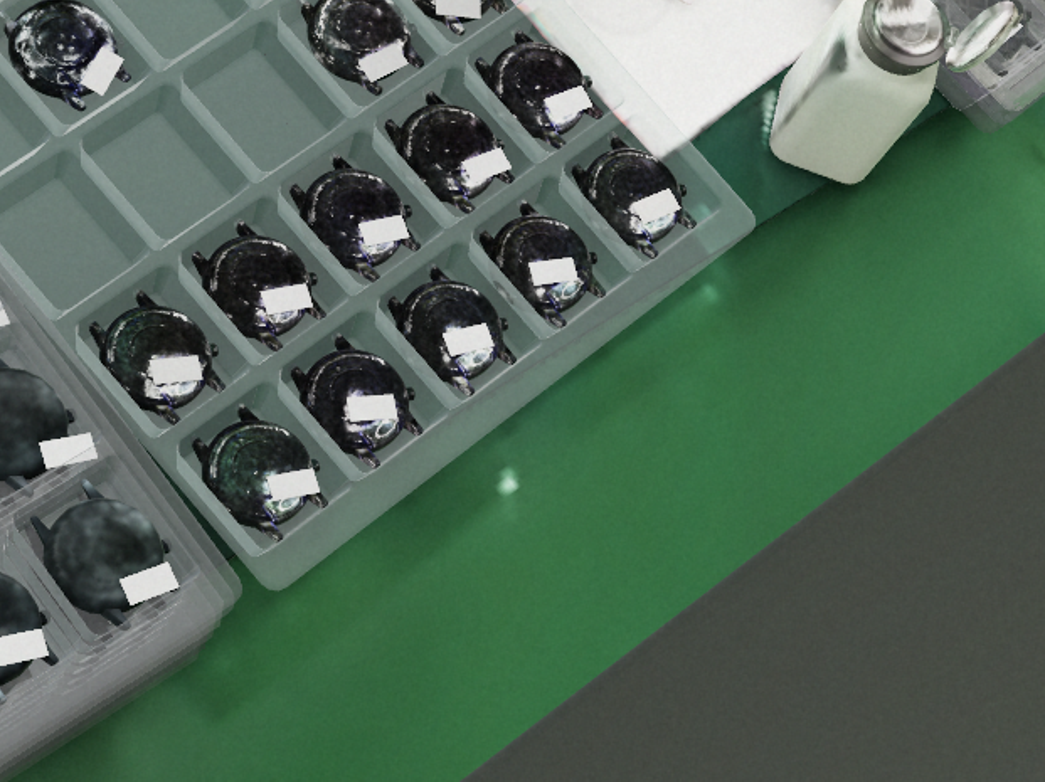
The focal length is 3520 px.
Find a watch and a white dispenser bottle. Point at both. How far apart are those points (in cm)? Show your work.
Watch: pixel (374, 406), depth ≈ 143.1 cm
White dispenser bottle: pixel (816, 101), depth ≈ 151.6 cm
Offset across the image ≈ 22.4 cm
Depth offset = 151.6 - 143.1 = 8.5 cm
Straight-line distance = √(offset across the image² + depth offset²) = √(22.4² + 8.5²) = 24.0 cm
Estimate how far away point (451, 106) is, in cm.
150.4
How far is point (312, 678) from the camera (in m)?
1.392
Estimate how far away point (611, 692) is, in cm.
51.9
